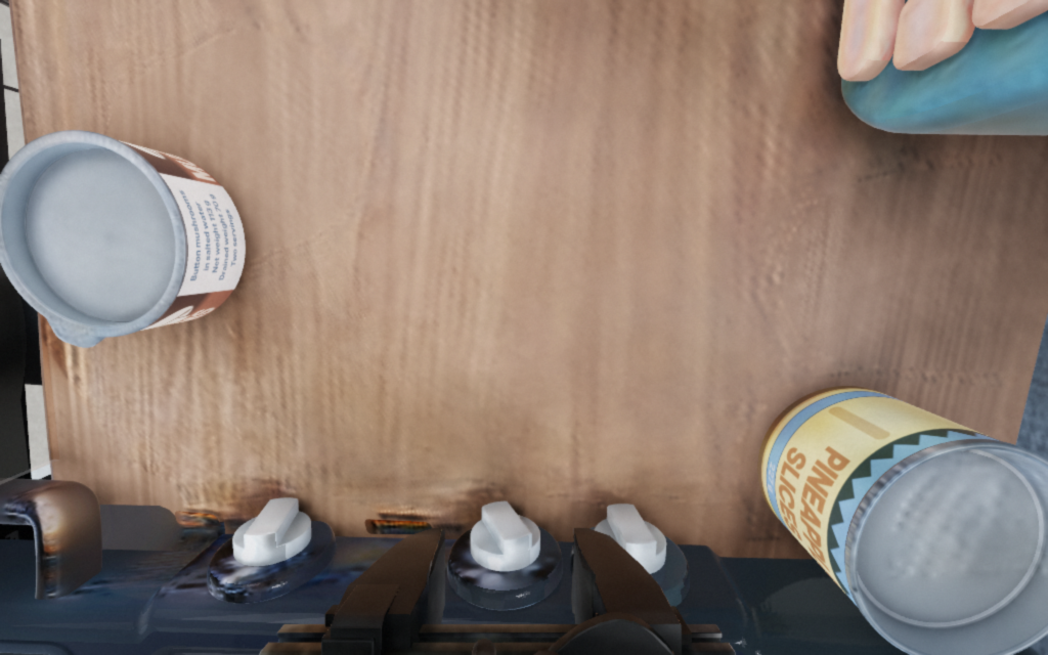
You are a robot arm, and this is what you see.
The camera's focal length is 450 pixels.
### In the real world, how wide is the stove knob near (516, 533)?
Approx. 2.6 cm.

